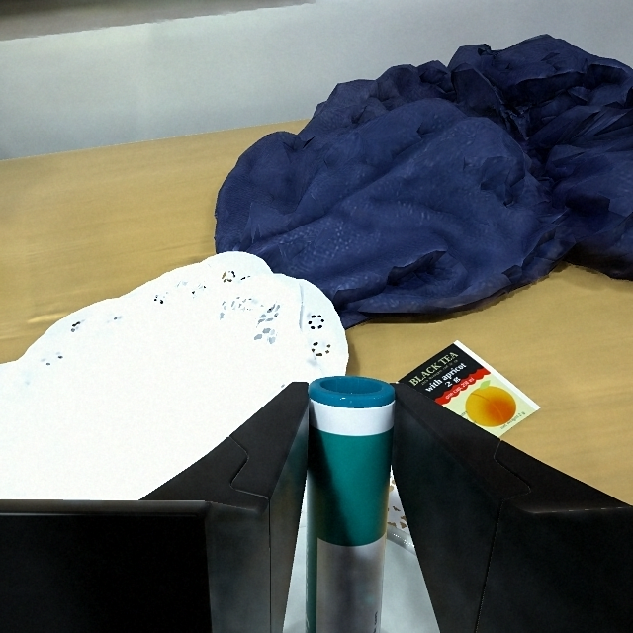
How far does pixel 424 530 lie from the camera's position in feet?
0.249

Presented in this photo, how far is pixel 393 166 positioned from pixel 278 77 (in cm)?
38.8

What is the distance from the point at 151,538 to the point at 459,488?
4.8cm

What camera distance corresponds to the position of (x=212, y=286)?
12.36 inches

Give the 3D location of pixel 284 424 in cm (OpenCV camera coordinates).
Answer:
(-0.6, 1.9, 7.4)

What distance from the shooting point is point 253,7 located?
556 mm

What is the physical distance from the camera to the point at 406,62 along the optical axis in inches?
24.71

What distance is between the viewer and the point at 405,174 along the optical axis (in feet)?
1.053

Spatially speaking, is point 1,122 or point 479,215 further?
point 1,122

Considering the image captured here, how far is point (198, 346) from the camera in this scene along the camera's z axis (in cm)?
29.0

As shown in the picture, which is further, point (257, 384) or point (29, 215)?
point (29, 215)

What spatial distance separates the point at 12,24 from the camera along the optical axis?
0.532 metres

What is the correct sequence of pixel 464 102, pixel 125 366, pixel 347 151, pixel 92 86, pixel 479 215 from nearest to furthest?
pixel 125 366, pixel 479 215, pixel 347 151, pixel 464 102, pixel 92 86

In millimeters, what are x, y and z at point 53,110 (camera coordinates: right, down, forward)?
(-374, -294, 602)

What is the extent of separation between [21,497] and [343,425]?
22.2 centimetres

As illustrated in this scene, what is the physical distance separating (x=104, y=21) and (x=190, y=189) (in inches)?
10.73

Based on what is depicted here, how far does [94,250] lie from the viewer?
15.99 inches
